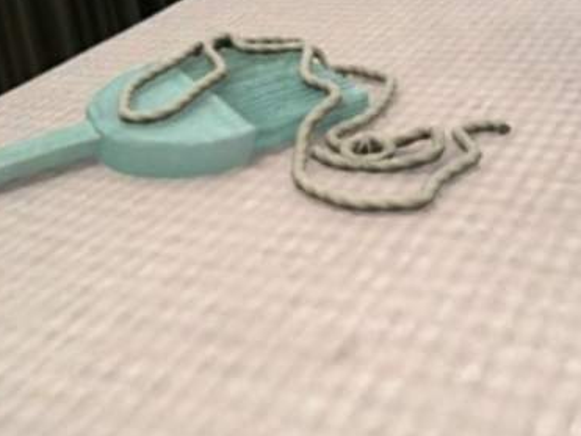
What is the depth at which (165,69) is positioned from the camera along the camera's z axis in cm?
40.7

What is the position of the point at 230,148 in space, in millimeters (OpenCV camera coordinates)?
(-23, -27, 339)

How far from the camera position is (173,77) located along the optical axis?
41.1 cm

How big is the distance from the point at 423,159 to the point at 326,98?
2.64 inches

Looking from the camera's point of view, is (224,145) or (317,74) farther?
(317,74)

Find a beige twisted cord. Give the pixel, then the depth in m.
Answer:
(381, 152), 0.326 m

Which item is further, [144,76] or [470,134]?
[144,76]

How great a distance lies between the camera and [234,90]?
39.1cm

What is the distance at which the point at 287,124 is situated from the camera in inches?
13.91

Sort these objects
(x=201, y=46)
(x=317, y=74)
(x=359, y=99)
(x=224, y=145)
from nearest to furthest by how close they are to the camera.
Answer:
(x=224, y=145), (x=359, y=99), (x=317, y=74), (x=201, y=46)

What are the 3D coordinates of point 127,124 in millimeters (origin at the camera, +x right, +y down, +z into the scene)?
(-68, -39, 367)

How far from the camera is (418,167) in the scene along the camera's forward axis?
1.052 feet

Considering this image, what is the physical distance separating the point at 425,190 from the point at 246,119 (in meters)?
0.093

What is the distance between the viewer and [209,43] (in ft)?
1.403

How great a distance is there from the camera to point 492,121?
338mm

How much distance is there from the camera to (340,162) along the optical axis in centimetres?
33.0

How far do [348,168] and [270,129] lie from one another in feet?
0.131

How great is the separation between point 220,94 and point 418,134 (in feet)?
0.325
